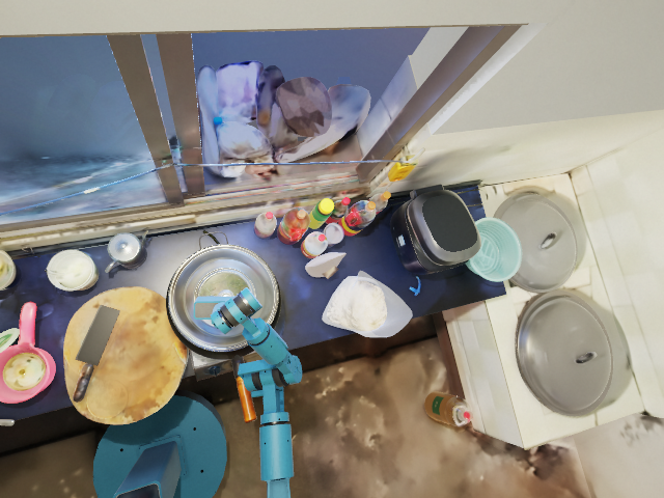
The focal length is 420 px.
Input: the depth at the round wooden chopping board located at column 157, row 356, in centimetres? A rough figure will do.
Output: Roughly 141 centimetres
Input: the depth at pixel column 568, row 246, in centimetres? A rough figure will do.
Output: Roughly 208 centimetres
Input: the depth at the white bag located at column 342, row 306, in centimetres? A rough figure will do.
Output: Roughly 158 centimetres
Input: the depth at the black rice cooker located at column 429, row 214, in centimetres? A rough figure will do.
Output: Roughly 159 centimetres
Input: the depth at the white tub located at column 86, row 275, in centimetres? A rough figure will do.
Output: Roughly 140 centimetres
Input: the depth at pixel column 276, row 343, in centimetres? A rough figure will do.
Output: Roughly 101 centimetres
